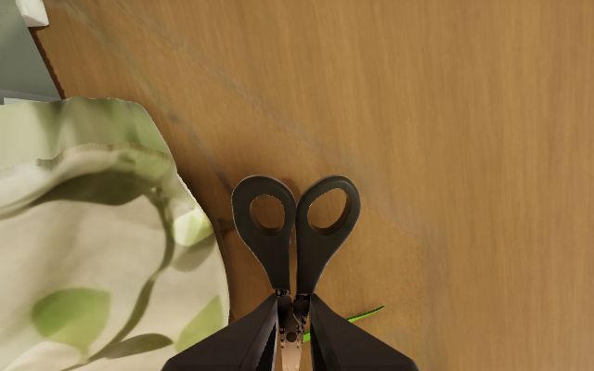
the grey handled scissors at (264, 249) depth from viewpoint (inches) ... 4.5
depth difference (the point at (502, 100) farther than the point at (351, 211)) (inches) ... 1.9
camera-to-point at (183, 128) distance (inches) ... 6.5
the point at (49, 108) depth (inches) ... 4.4
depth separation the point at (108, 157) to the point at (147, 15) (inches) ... 1.7
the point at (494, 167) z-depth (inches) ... 6.7
